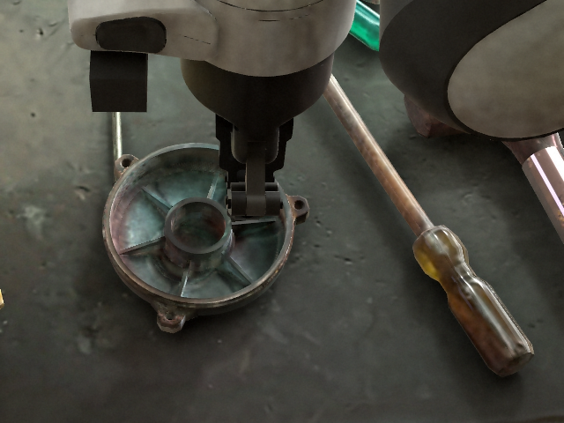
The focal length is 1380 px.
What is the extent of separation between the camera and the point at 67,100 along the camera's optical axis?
2.899 ft

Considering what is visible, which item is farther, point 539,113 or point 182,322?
point 182,322

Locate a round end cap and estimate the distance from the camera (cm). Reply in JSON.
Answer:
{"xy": [161, 220], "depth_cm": 83.3}

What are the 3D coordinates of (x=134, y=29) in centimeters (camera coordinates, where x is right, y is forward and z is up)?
(-6.5, 60.5, 8.0)

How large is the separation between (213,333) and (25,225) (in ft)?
0.44

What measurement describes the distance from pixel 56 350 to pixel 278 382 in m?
0.13

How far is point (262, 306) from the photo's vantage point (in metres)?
0.81

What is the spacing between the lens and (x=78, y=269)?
2.690ft

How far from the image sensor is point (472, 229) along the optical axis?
84.8 cm

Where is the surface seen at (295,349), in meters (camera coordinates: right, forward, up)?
(0.008, 0.800, -0.080)

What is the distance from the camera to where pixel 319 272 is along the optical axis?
0.83 m

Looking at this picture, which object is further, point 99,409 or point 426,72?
point 99,409

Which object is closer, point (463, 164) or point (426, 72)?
point (426, 72)

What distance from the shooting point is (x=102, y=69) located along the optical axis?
2.021ft

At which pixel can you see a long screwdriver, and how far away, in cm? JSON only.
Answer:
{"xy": [474, 308], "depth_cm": 78.9}

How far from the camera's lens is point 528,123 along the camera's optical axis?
0.51 meters

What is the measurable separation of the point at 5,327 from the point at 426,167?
278mm

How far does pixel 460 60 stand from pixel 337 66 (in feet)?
1.40

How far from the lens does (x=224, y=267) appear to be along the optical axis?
2.686 feet
